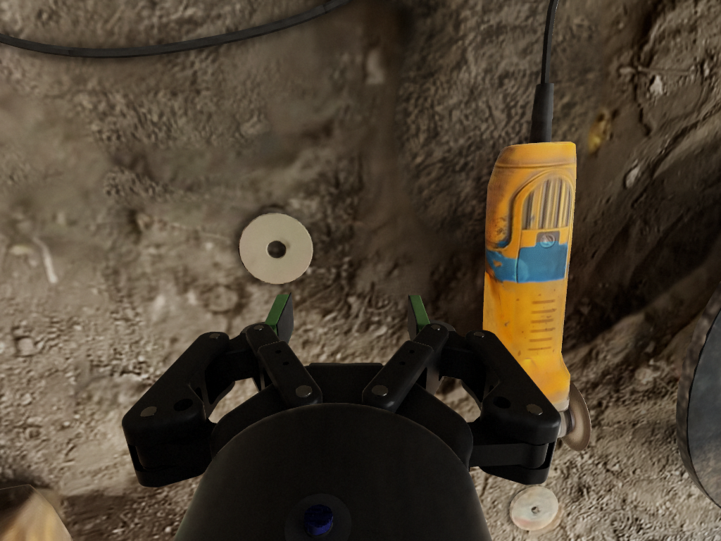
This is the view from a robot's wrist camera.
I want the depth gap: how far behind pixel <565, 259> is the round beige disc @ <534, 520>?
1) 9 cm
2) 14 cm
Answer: 2
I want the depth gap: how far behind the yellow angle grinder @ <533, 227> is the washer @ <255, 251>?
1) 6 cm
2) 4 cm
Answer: 2
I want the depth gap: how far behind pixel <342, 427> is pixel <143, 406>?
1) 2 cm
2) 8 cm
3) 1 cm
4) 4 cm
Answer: 4
